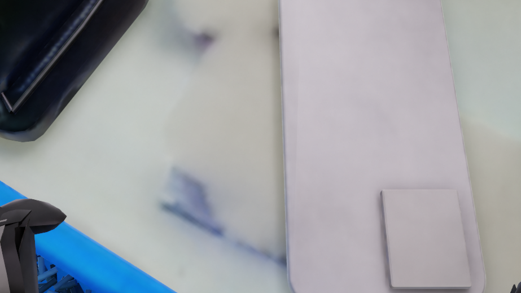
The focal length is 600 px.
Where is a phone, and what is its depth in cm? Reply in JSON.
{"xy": [347, 77], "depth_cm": 28.4}
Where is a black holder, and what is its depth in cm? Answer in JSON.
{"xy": [43, 31], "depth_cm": 28.6}
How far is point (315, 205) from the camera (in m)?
0.260
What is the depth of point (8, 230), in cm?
11.2
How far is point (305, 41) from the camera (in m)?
0.293
